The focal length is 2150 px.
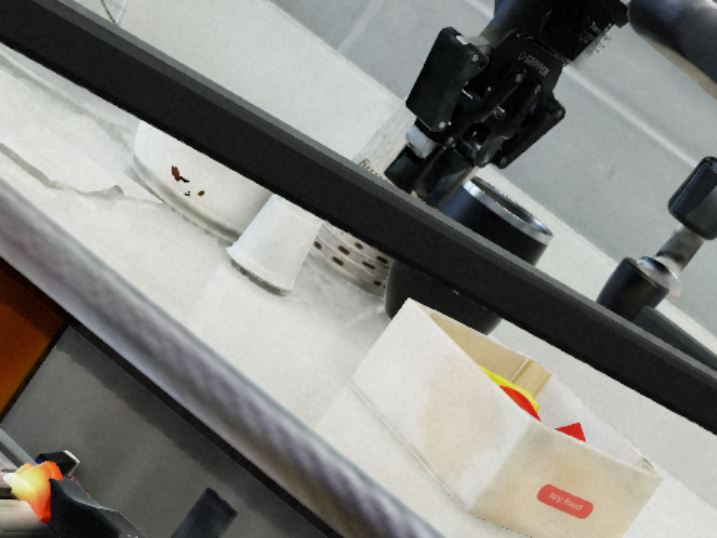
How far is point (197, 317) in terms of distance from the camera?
120.0 cm

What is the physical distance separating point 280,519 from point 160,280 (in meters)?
0.156

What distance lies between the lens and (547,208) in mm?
1733

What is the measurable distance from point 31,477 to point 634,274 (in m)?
0.285

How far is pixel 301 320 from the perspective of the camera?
1.353m

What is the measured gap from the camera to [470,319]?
4.921 ft

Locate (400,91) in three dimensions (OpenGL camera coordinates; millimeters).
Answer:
(35, 146, -1772)

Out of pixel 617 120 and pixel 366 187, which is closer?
pixel 366 187

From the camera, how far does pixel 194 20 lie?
1.816 metres

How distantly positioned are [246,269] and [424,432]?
19.6 cm

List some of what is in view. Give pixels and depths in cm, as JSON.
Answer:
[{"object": "wooden box", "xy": [579, 513], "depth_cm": 124.0}, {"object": "creased white paper", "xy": [8, 105], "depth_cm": 131.5}]

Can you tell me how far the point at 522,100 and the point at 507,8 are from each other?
0.064 metres

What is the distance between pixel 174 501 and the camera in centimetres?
118.3

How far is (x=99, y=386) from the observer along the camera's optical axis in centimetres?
119.8

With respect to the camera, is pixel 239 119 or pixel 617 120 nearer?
pixel 239 119

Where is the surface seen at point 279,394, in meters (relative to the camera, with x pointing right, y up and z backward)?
(-0.042, -0.068, -1.164)

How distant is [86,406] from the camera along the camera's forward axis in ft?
3.937
